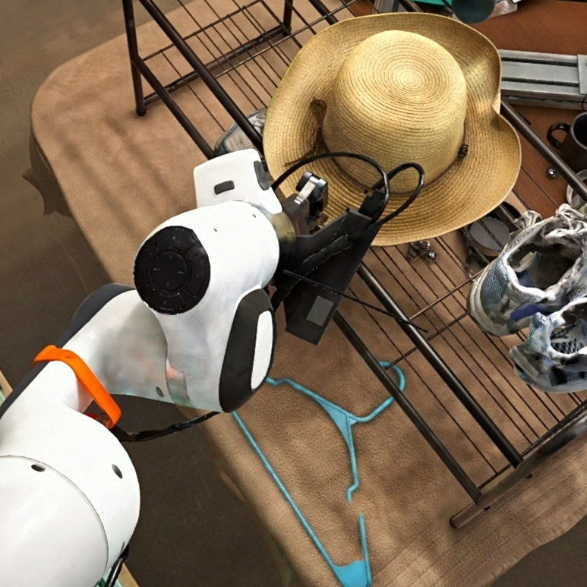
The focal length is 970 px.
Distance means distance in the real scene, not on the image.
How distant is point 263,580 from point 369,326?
0.812m

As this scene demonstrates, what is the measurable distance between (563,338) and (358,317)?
424 millimetres

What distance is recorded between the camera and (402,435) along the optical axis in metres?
1.339

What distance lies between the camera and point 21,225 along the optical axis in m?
2.257

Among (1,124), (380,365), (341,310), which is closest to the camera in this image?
(380,365)

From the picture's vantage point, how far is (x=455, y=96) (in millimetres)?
1057

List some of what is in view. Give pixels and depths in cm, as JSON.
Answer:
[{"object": "dark mug", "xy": [580, 154], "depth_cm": 146.8}, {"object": "blue clothes hanger", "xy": [348, 574], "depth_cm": 125.4}]

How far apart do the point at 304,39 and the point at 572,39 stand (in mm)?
459

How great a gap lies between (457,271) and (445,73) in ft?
1.440

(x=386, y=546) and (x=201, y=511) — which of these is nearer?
(x=386, y=546)

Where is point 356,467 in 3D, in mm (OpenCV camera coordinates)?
(85, 235, 1316)

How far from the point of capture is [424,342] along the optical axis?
1057 millimetres

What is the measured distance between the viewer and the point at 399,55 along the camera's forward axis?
108.1cm

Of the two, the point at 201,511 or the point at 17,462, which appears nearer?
the point at 17,462

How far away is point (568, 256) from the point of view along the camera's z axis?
103.6 cm

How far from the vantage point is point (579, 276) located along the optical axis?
100.3 cm

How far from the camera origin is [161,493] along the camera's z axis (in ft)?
6.687

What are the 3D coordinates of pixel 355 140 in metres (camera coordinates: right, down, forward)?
(0.068, -0.167, 1.055)
